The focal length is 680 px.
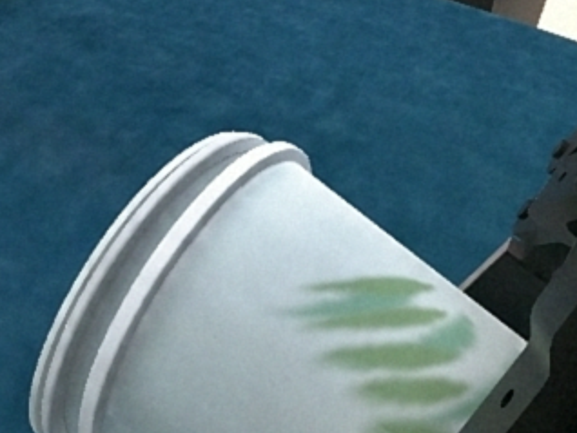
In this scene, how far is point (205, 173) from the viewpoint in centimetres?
12.5

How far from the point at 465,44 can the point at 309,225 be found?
0.222m

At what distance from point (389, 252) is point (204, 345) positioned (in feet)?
0.124

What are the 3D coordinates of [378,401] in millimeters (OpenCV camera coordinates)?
(15, 30, 109)

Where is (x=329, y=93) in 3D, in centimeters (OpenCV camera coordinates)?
(1.7, -5.1, 27.4)

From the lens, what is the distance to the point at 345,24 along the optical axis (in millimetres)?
317

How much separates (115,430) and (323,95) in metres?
0.179

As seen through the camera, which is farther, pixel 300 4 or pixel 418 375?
pixel 300 4

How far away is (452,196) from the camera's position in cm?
23.4

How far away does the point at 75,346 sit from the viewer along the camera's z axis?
0.118m

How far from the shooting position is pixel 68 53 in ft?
0.925

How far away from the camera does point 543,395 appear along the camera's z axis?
0.228 ft

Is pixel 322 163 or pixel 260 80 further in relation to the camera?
pixel 260 80

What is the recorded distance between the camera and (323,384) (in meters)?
0.110

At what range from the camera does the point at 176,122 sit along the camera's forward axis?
0.254m

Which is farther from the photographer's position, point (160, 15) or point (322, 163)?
point (160, 15)

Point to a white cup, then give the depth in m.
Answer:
(283, 327), 0.112 m
